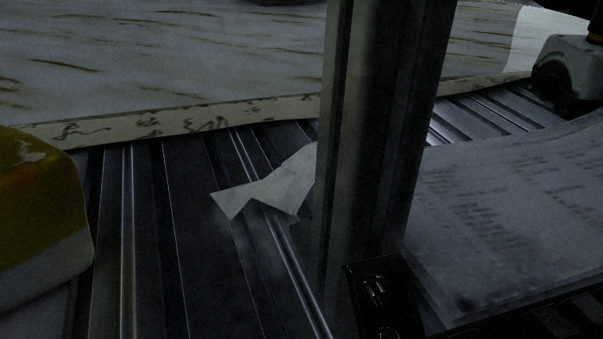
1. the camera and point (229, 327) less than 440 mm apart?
yes
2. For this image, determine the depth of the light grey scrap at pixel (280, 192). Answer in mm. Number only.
233
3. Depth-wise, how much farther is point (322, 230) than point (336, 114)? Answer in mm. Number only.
24
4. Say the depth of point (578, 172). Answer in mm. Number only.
290
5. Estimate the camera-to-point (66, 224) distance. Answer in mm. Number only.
191
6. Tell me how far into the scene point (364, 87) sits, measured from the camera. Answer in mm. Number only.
127
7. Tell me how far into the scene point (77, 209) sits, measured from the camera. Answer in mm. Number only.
192
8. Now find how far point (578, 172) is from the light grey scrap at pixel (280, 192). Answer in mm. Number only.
211
